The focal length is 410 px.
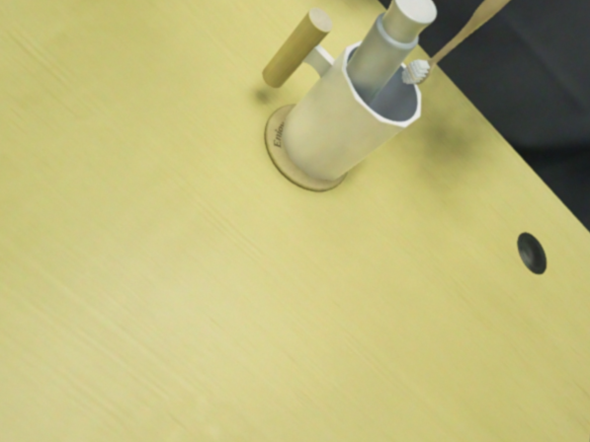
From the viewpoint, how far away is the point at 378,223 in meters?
0.43

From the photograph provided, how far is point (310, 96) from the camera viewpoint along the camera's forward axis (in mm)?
365

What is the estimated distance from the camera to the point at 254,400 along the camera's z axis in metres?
0.31

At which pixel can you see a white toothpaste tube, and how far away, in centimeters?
[379,64], 29.3 centimeters

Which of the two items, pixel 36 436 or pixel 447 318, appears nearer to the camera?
pixel 36 436

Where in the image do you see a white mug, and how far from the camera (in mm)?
[340,126], 340 mm

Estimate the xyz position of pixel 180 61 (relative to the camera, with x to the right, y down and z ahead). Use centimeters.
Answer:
(-10.7, -14.9, 38.1)

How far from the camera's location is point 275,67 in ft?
1.19

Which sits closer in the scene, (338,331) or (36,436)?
(36,436)

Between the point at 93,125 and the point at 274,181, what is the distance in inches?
6.21

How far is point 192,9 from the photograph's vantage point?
0.41 m

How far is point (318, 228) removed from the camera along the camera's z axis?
15.49 inches

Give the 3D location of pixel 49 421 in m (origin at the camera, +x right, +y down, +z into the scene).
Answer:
(-0.146, 0.119, 0.247)

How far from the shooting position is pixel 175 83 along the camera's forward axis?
0.37 m

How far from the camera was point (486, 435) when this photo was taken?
0.41 metres

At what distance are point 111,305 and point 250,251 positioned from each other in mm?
115

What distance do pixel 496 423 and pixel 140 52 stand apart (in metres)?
0.49

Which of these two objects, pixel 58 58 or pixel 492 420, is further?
pixel 492 420

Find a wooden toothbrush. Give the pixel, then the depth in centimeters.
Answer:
(425, 67), 32.1 centimeters

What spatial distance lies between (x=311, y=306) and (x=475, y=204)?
292 millimetres

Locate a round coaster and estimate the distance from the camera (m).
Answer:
(272, 124), 0.403 m
